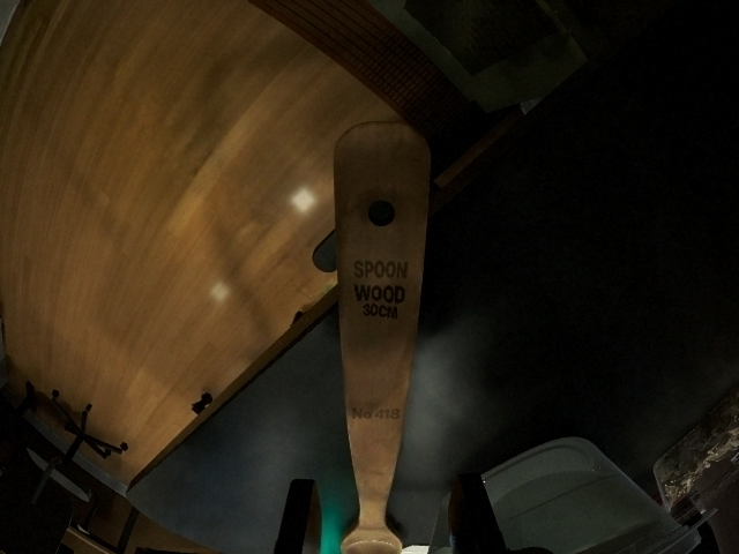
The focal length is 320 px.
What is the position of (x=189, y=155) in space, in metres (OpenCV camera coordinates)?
(-0.489, -0.332, 0.737)

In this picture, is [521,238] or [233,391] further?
[233,391]

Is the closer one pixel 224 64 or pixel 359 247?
pixel 359 247

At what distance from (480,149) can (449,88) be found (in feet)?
0.575

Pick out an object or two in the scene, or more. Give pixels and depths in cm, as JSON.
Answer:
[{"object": "wooden spoon", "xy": [360, 179], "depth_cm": 6.8}]

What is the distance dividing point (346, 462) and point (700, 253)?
18.4 cm

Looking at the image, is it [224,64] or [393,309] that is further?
[224,64]

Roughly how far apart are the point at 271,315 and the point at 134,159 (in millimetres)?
656

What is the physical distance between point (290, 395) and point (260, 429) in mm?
30

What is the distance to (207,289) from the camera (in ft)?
3.040

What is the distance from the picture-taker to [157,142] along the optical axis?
713 millimetres

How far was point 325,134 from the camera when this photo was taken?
729mm

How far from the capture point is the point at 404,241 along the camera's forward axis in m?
0.075

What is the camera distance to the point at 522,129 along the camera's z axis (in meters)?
0.073

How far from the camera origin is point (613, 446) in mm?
144

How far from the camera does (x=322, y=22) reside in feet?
1.948

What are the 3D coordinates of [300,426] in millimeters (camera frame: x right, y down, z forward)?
(-28, 61, 119)

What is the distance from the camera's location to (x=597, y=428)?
0.130 metres
